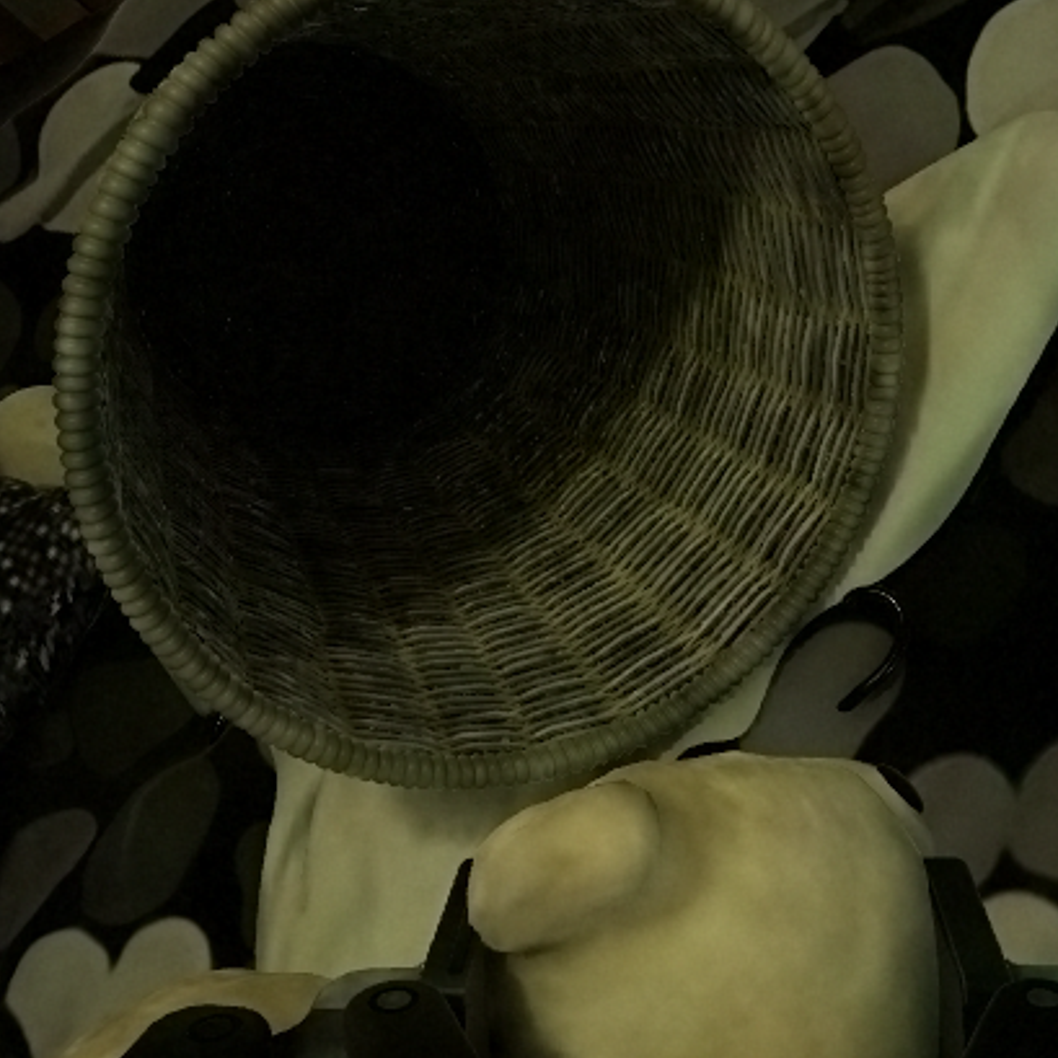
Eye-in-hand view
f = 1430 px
How wide should I open the fingers to get around the woven wicker basket at (319, 283), in millimeters?
273 mm.
Please compare the thin dark curved strip at (904, 619) and the woven wicker basket at (319, 283) and say which is nearer to the camera.
The thin dark curved strip.
